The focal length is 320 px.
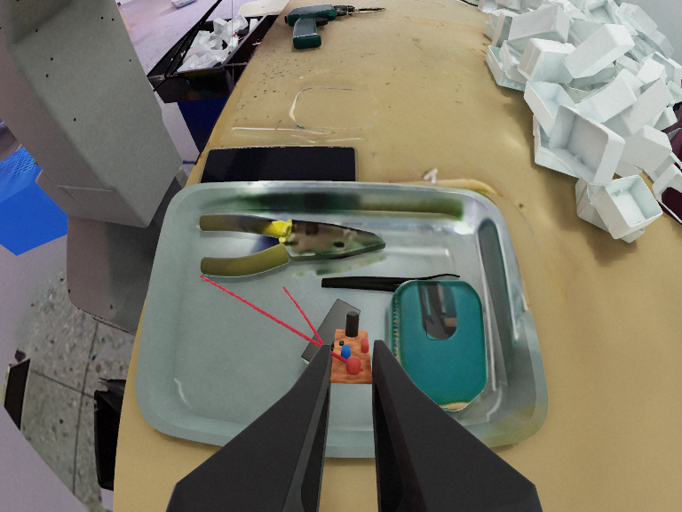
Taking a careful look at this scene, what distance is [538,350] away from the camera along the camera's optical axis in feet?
0.656

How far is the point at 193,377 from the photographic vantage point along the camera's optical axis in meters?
0.215

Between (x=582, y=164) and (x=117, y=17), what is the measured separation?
0.617 m

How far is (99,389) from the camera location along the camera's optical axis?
769 mm

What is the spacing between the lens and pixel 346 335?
0.133 metres

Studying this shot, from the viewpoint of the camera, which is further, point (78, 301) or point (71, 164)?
point (78, 301)

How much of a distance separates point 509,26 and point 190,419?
63.2cm

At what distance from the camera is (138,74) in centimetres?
37.7

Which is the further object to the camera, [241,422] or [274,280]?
[274,280]

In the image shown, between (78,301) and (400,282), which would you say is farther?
(78,301)

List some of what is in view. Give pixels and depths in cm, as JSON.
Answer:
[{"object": "white enclosure", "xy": [533, 26], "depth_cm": 29.9}, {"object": "circuit board", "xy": [357, 350], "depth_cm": 12.1}]

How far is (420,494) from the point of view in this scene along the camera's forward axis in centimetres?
3.9

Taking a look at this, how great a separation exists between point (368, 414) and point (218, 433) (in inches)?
4.05

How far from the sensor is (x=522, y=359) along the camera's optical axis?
0.666ft

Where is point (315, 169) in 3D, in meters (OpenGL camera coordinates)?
(-0.024, 0.082, -0.296)

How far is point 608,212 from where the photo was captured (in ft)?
0.781

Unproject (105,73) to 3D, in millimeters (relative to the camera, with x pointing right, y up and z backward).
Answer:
(-327, 253, -311)

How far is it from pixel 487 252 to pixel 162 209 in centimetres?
56.8
